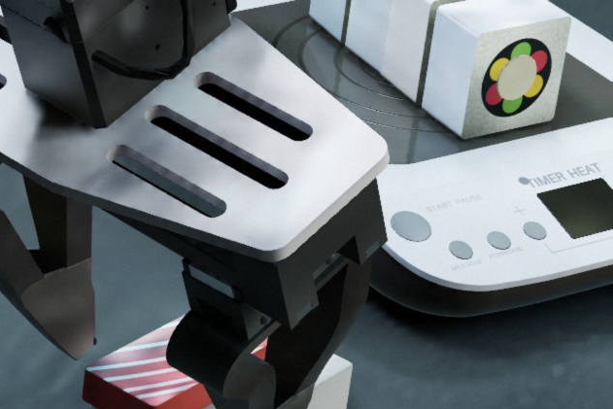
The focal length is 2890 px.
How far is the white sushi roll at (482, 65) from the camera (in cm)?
94.9
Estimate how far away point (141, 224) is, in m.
0.692
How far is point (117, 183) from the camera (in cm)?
67.5
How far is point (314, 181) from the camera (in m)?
0.665
